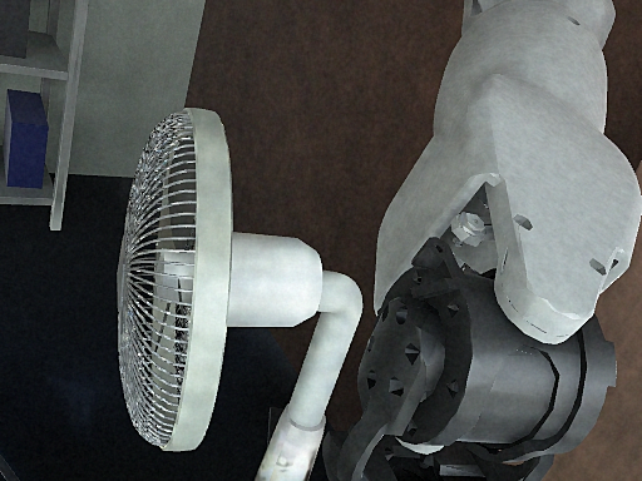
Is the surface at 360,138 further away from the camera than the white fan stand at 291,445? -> Yes
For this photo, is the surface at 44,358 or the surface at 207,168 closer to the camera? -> The surface at 207,168
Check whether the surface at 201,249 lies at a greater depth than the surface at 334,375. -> No
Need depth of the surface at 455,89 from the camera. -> About 371 millimeters
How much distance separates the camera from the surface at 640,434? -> About 548 millimeters
